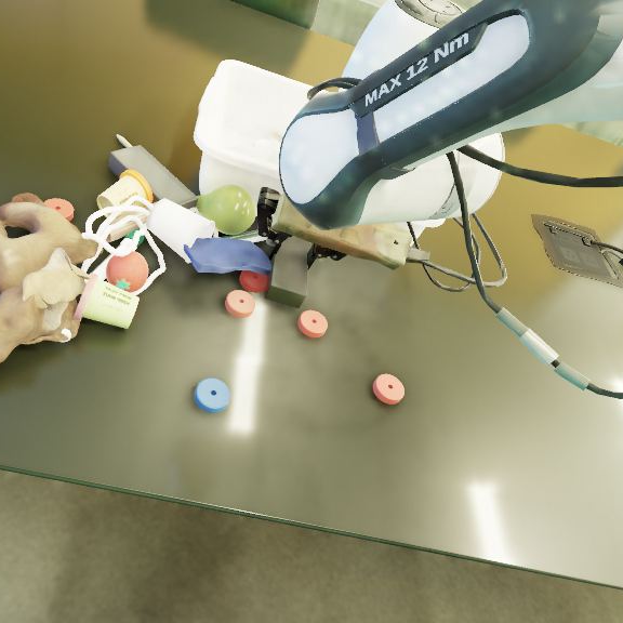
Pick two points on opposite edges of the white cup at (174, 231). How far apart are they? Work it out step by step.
Physical span ≈ 4.9 cm
Edge pixels: (165, 243), (190, 211)
Span in pixels = sqrt((190 - 165)^2 + (243 - 211)^2) = 41 px
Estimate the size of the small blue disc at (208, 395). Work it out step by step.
Physical span ≈ 3.7 cm
Edge pixels: (194, 395), (230, 395)
Span in pixels = 230 - 194 = 36 px
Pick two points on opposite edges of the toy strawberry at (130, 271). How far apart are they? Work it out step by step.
Physical span ≈ 4.5 cm
Edge pixels: (108, 260), (146, 279)
Span in pixels = sqrt((146 - 108)^2 + (279 - 260)^2) = 42 px
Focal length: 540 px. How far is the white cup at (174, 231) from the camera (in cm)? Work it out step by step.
Distance from the camera = focal length * physical span / span in pixels = 540 * 4.9 / 41 = 64.5 cm
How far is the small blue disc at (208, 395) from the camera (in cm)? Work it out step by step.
Distance from the camera = focal length * physical span / span in pixels = 540 * 3.7 / 36 = 55.5 cm
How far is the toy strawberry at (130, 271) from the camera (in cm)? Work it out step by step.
Distance from the camera = focal length * physical span / span in pixels = 540 * 4.5 / 42 = 57.9 cm
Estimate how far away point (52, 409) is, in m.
0.505
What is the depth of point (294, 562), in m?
1.219
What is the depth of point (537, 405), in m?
0.710
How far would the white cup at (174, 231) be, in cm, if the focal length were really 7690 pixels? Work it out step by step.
Distance from the camera = focal length * physical span / span in pixels = 7690 * 4.9 / 41 = 919.0 cm
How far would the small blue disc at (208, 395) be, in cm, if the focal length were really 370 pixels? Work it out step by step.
Distance from the camera = focal length * physical span / span in pixels = 370 * 3.7 / 36 = 38.0 cm
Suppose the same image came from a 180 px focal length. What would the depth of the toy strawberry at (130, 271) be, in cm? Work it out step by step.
Distance from the camera = focal length * physical span / span in pixels = 180 * 4.5 / 42 = 19.3 cm
